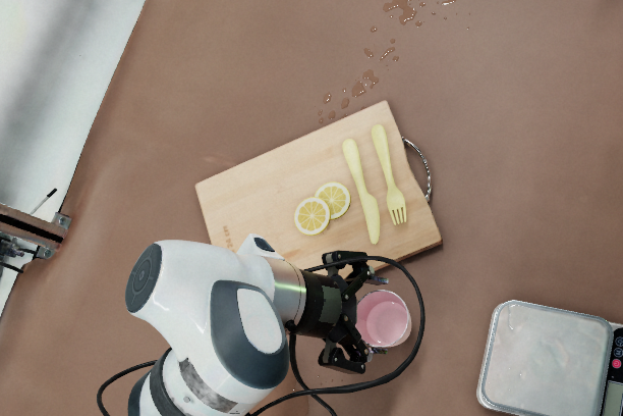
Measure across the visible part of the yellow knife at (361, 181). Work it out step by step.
Real span ≈ 16.2 cm
Edge pixels: (348, 138), (378, 237)
Apparent span = √((378 - 348)² + (237 - 138)²) = 103 px
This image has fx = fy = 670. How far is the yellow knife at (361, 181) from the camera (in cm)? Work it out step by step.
Distance from the camera = focal length × real span / apparent span = 670 × 16.2 / 103 = 105.4 cm
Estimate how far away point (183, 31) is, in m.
1.15
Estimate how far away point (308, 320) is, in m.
0.74
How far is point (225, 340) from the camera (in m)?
0.59
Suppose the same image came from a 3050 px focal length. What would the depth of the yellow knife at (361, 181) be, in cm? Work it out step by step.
Distance from the camera = focal length × real span / apparent span = 3050 × 16.2 / 103 = 479.7 cm
